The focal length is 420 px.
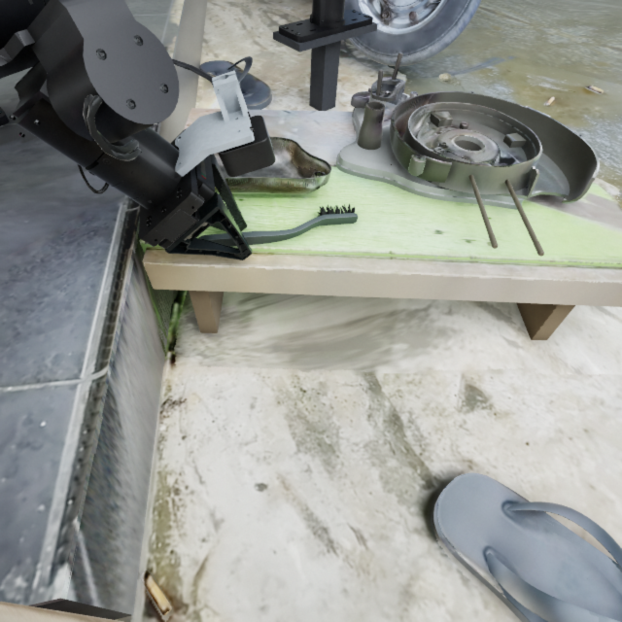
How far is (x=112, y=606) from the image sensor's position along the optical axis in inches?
12.01

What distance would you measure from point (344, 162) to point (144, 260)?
0.276 metres

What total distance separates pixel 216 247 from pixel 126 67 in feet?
0.590

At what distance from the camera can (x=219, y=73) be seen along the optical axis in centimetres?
101.8

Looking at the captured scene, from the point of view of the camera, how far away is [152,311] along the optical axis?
46.5cm

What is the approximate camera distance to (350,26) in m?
0.826

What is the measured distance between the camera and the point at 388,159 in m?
0.534

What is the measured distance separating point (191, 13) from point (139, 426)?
100.2cm

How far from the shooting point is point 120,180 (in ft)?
1.063

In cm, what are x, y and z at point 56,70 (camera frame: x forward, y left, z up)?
(24.6, 15.0, 14.2)

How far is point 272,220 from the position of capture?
18.30 inches

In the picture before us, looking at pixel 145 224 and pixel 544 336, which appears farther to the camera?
pixel 544 336

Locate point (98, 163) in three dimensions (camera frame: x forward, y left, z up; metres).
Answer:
(0.310, 0.158, 0.109)

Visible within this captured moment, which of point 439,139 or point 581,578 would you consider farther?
point 439,139

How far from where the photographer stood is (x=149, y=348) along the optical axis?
17.47 inches

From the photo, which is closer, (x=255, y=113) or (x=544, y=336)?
(x=544, y=336)

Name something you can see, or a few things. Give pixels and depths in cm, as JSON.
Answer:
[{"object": "small wire brush", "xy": [340, 217], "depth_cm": 45.7}, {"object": "grey metal engine cover", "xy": [464, 146], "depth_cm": 56.0}, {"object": "blue-grey flip flop", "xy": [504, 524], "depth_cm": 39.1}, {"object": "cigarette butt", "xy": [166, 605], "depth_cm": 34.7}]

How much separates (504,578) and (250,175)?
489mm
